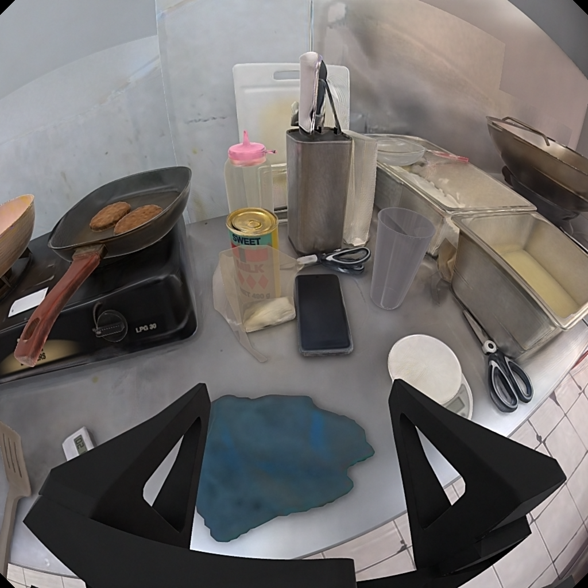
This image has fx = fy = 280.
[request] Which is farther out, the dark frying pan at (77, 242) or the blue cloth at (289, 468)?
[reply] dark frying pan
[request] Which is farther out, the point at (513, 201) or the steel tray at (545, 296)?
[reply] point at (513, 201)
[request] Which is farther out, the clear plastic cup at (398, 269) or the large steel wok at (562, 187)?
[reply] large steel wok
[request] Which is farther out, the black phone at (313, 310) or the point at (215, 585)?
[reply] black phone at (313, 310)
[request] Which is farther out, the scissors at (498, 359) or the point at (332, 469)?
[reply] scissors at (498, 359)
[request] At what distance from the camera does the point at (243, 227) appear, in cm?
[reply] 36.3
